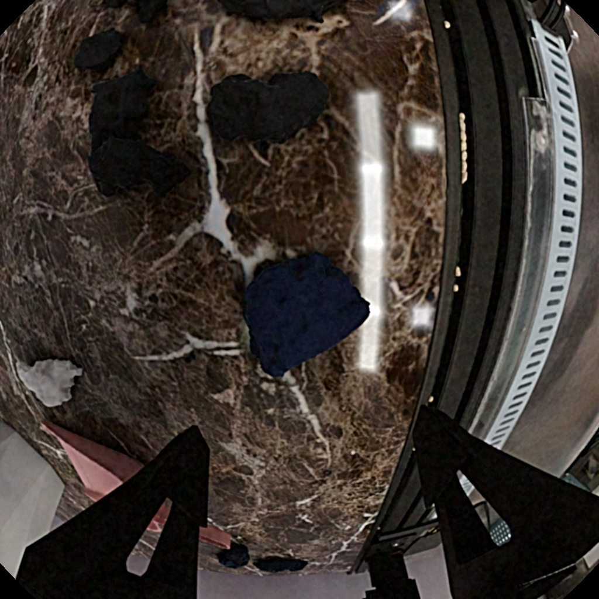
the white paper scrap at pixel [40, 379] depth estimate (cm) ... 12.9
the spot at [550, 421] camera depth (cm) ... 20.4
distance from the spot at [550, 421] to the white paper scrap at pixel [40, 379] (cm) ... 49.5
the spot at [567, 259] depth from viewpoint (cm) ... 12.9
